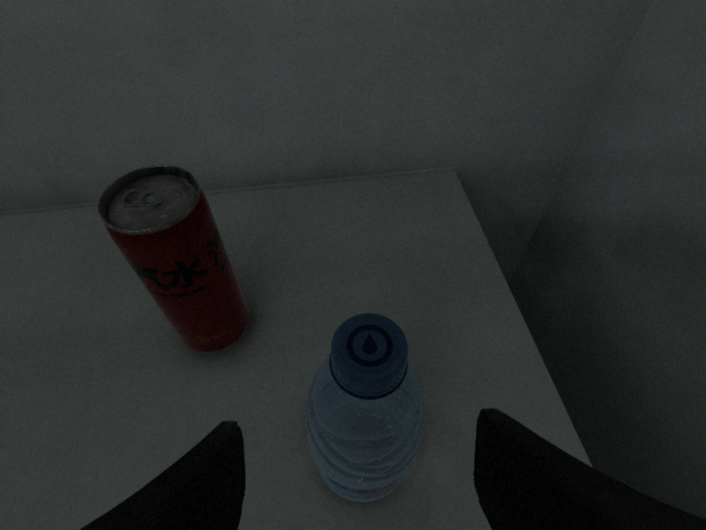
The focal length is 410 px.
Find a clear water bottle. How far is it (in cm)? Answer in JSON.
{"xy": [358, 444], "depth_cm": 18.4}
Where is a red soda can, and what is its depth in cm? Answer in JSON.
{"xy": [187, 272], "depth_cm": 25.0}
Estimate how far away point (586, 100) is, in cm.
43.3
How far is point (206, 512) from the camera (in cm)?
8.2
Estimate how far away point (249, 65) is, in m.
0.353
